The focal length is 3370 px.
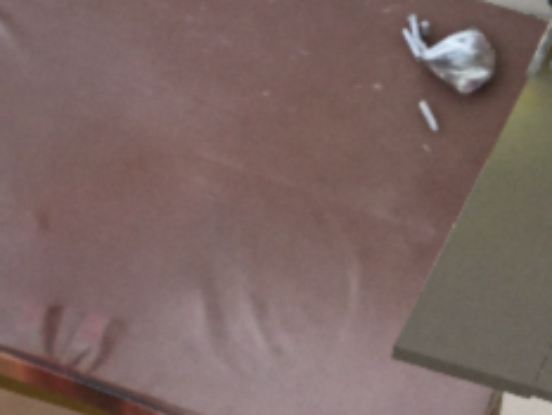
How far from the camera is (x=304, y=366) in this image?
2.90 meters

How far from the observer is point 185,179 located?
300.6cm

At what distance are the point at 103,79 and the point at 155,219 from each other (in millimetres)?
163

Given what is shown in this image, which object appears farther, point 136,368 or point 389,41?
point 389,41

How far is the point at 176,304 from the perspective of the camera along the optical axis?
2929 mm

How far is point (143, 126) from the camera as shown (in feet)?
9.97

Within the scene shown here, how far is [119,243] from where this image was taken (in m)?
2.96

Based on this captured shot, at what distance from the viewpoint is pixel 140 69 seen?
10.089 ft

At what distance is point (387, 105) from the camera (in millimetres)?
3044

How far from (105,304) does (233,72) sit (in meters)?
0.28

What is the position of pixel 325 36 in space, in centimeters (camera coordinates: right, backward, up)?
(4.6, -309.6, 15.7)

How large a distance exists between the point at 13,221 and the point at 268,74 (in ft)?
0.92

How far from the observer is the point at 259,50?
10.136 feet

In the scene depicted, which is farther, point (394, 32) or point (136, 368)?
point (394, 32)

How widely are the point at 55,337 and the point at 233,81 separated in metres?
0.32

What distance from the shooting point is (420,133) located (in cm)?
302.5

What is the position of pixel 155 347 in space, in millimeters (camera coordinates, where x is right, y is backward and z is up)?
(-104, -2903, -121)

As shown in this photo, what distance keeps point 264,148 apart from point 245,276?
0.454 feet

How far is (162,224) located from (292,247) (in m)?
0.12

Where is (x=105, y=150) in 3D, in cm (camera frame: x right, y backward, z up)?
(-15.3, -302.2, 5.1)
